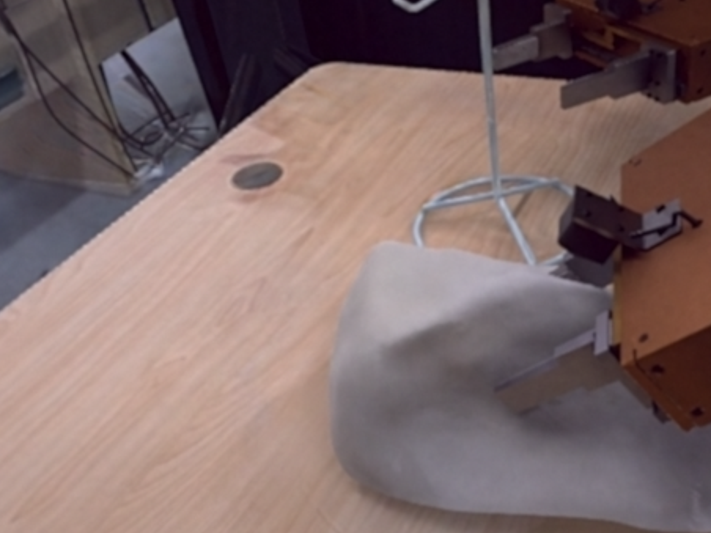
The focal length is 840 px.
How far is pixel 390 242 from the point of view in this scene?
484mm

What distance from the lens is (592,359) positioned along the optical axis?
0.37 m

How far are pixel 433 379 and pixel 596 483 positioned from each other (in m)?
0.09

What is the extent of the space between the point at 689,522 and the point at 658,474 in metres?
0.03

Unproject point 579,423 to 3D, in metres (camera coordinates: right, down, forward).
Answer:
(0.111, 0.078, 0.415)

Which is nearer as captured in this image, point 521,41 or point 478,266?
point 478,266

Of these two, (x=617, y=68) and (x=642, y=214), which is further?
(x=617, y=68)

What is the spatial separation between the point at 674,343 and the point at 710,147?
0.12 m

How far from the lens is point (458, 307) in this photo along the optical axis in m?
0.39

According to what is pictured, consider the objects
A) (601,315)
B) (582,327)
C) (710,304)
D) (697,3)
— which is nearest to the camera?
(710,304)

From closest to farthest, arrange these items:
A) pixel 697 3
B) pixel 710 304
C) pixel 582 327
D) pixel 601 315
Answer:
1. pixel 710 304
2. pixel 601 315
3. pixel 582 327
4. pixel 697 3

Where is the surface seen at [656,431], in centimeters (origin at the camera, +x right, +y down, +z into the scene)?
(14.4, 7.9, 40.2)

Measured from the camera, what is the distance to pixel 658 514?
401 mm

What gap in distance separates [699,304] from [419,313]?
0.13 metres

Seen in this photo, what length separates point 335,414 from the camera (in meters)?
0.46

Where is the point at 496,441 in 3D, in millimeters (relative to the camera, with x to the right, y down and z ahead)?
(71, 88, 424)

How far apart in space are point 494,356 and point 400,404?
0.05m

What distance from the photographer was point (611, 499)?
0.41 m

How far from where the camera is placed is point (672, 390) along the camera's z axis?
324 mm

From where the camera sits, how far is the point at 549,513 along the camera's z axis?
1.355 feet

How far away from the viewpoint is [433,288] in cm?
41.1

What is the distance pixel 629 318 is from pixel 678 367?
0.03m

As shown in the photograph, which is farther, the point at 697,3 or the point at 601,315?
the point at 697,3
